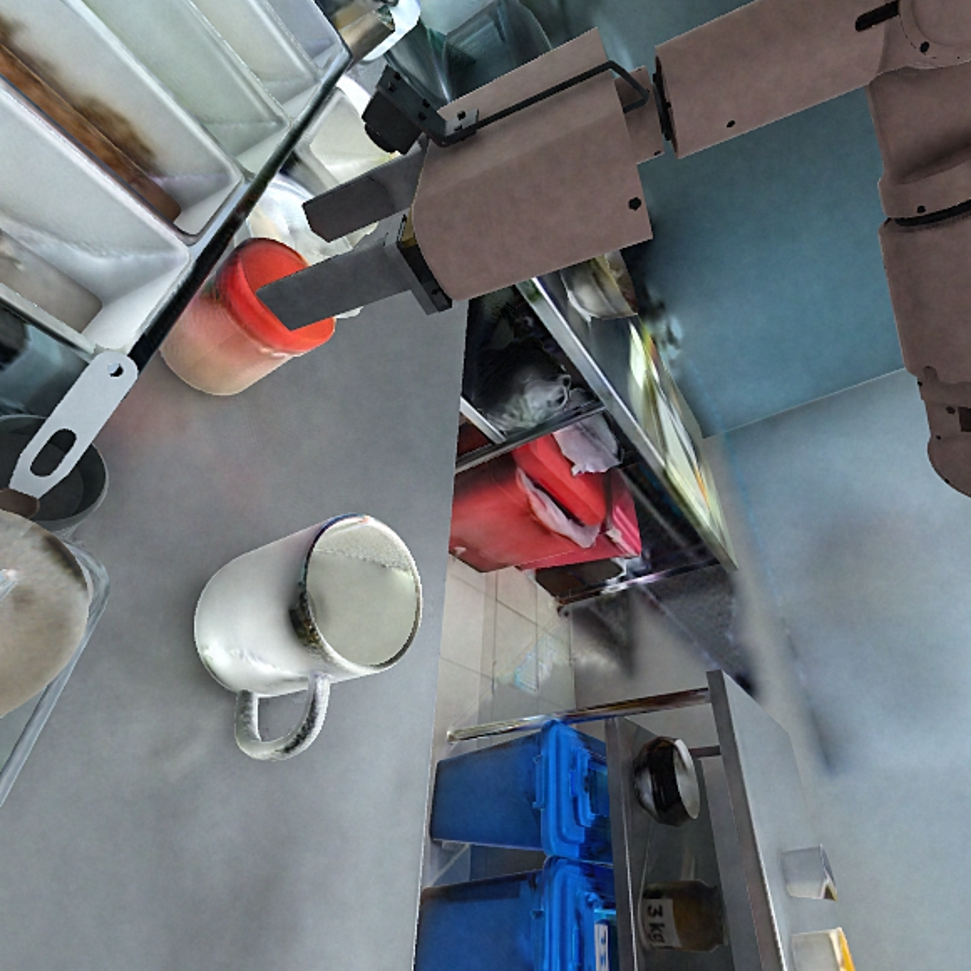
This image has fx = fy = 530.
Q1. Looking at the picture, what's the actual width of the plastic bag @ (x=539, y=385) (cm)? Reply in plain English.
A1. Approximately 26.2 centimetres.

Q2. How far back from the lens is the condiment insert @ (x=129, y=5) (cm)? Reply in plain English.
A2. 33.1 centimetres or so.

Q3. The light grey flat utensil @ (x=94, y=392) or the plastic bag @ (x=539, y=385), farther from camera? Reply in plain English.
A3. The plastic bag is more distant.

